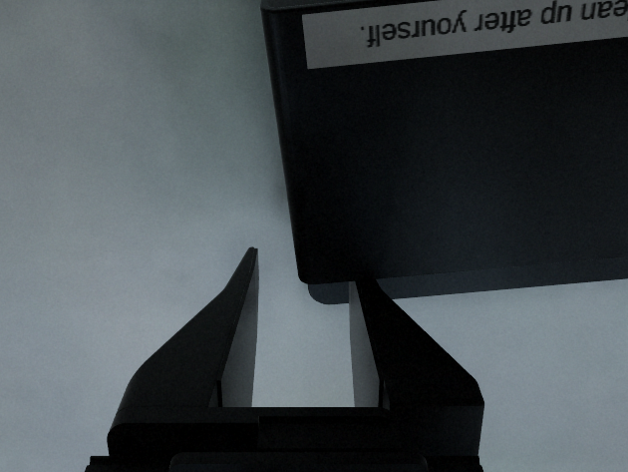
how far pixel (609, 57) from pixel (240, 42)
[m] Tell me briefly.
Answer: About 0.095 meters apart.
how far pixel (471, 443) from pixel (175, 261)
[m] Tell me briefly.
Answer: About 0.126 meters apart.
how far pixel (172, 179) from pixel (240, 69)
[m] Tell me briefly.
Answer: About 0.044 meters apart.
